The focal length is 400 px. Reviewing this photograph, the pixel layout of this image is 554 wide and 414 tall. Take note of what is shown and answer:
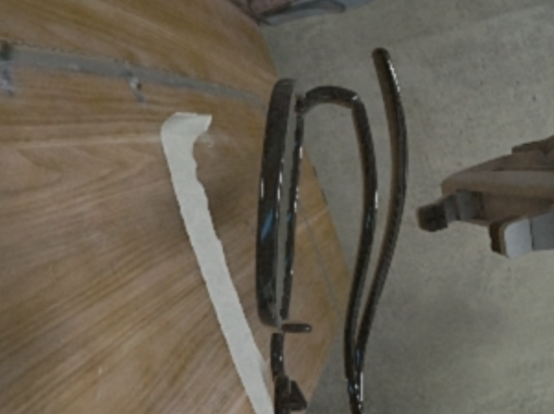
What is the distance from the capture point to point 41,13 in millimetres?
284

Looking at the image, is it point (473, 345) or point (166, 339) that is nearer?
point (166, 339)

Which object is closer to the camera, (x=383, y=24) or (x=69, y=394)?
(x=69, y=394)

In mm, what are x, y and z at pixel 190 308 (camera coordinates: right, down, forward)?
(-81, 93, 358)

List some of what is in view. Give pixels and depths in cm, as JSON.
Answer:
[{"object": "white bandage", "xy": [227, 299], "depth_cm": 42.1}, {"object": "folded glasses", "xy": [275, 218], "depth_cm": 6.8}]

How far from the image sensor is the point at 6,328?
185 millimetres

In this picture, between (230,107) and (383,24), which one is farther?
(383,24)

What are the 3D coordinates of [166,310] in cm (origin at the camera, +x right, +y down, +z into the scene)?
(-9.5, 8.7, 32.6)

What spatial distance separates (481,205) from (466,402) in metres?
0.944

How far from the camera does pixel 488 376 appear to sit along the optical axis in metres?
0.920

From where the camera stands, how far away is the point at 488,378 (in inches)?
36.24

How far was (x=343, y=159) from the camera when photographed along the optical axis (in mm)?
988

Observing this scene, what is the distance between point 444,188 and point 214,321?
25.2 cm

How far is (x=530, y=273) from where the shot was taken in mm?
867

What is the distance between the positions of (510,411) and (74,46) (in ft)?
4.150

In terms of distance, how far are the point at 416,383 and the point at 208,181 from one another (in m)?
0.863

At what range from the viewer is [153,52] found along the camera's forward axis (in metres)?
0.449

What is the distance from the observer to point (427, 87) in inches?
35.64
